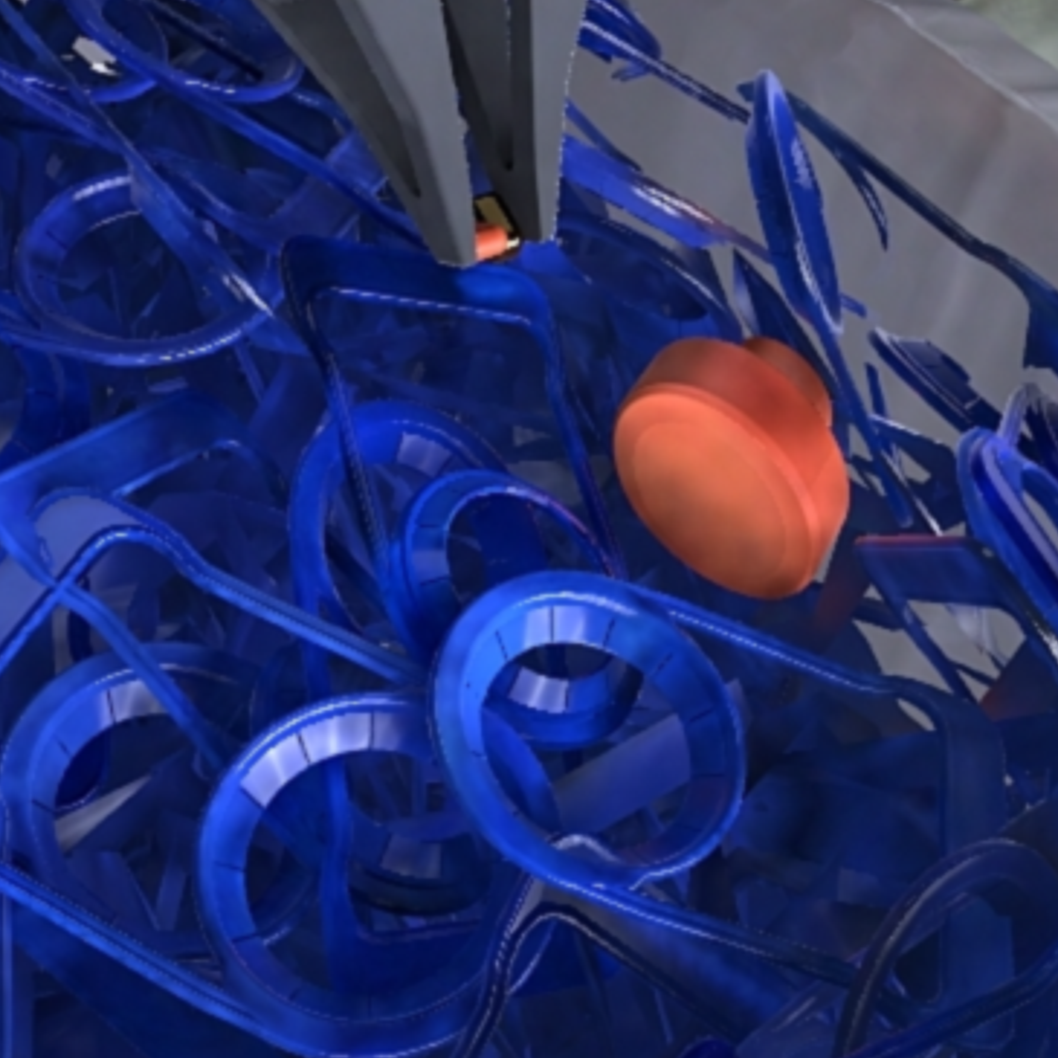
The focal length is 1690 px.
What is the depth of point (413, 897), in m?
0.307
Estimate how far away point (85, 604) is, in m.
0.303
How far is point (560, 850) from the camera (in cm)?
28.3
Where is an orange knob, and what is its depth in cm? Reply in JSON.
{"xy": [752, 433], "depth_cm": 35.3}
